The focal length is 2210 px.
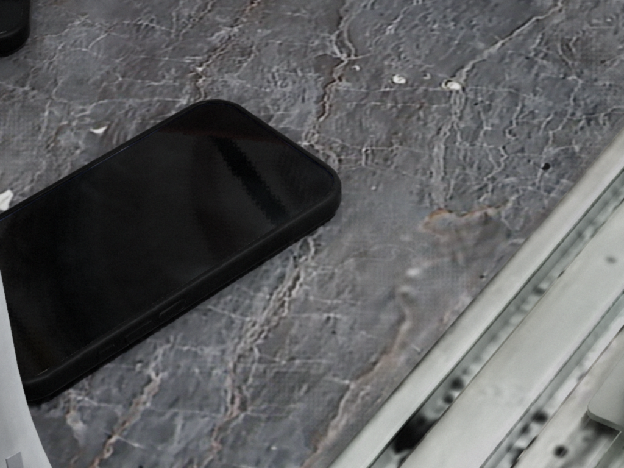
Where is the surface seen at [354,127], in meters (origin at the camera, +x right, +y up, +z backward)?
(0.016, 0.039, -0.818)

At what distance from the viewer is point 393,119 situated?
0.821 metres

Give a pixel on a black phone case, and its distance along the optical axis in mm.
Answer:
[90, 358], 720 mm

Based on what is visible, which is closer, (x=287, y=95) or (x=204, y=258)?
(x=204, y=258)

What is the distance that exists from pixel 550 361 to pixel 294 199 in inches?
4.42

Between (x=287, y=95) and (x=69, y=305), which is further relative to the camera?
(x=287, y=95)

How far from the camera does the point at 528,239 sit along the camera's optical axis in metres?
0.767

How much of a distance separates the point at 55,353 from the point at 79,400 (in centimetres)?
1.7

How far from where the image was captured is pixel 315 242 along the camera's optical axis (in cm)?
77.3

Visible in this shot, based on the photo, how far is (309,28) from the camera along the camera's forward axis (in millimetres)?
863

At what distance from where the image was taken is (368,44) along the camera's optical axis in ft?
2.804

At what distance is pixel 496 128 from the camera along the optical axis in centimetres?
81.6

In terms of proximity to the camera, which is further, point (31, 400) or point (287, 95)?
point (287, 95)

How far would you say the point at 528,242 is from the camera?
766 millimetres

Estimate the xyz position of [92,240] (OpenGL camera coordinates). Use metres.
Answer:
(-0.076, -0.002, -0.760)

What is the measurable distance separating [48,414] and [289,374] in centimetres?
8.0

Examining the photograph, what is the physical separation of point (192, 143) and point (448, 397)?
5.64 inches

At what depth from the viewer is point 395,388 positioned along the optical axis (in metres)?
0.717
